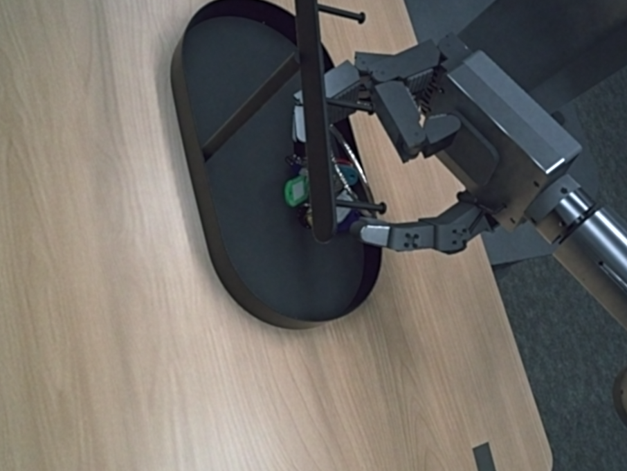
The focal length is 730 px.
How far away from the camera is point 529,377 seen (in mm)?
1588

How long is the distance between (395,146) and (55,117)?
0.26m

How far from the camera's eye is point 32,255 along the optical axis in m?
0.52

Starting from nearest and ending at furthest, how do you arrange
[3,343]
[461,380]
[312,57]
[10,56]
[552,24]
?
[312,57], [3,343], [10,56], [461,380], [552,24]

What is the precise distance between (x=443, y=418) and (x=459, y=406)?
0.02 metres

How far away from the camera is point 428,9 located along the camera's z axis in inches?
47.18

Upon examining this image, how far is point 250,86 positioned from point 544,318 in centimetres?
121.5

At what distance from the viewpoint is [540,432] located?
68.7 cm

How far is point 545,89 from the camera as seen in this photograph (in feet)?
3.18

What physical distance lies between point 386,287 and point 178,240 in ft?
0.64

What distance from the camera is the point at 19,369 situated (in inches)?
19.34

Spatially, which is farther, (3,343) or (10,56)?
(10,56)

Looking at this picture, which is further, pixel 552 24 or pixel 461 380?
pixel 552 24

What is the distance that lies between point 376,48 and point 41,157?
1.186 feet

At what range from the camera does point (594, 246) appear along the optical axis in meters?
0.48

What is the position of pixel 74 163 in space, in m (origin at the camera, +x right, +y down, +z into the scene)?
(-0.181, -0.054, 0.557)

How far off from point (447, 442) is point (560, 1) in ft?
1.86

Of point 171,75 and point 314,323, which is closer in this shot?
point 314,323

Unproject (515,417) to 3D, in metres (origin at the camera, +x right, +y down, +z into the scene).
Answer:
(0.188, 0.170, 0.679)

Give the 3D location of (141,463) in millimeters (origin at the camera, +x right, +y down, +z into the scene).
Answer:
(-119, 158, 508)

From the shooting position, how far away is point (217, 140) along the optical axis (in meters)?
0.56

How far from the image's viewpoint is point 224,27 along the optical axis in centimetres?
66.5

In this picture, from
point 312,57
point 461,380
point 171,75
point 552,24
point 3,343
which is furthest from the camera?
point 552,24
